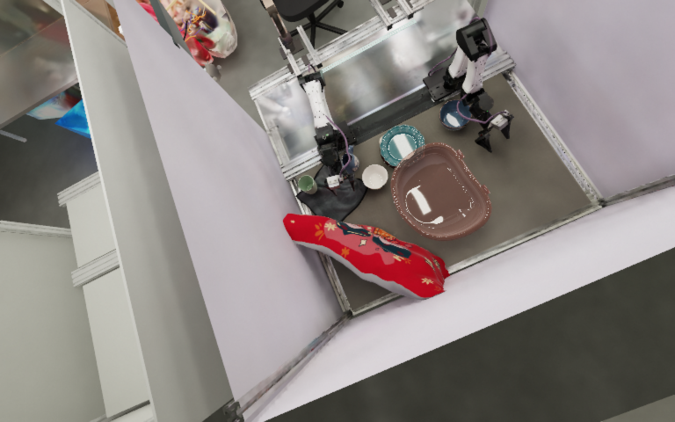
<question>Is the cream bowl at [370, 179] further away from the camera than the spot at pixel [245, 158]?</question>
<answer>yes</answer>
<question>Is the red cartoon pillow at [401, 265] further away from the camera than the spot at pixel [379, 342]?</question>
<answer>yes</answer>
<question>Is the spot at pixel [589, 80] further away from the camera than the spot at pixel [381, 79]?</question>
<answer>no</answer>
